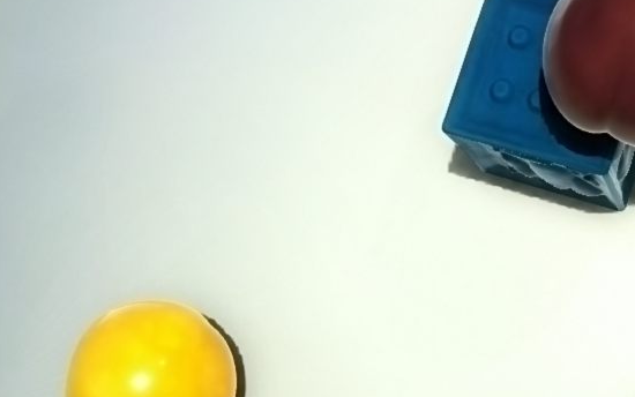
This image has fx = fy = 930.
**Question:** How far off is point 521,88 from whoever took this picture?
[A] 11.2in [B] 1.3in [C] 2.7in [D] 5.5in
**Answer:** A

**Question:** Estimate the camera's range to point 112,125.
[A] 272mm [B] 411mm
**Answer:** B

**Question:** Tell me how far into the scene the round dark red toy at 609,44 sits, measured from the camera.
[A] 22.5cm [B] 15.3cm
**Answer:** A

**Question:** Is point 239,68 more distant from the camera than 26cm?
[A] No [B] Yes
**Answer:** B

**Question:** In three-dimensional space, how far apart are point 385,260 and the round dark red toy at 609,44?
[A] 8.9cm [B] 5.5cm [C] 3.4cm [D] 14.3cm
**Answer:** D

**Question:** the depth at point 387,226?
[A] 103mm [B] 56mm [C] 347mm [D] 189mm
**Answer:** C

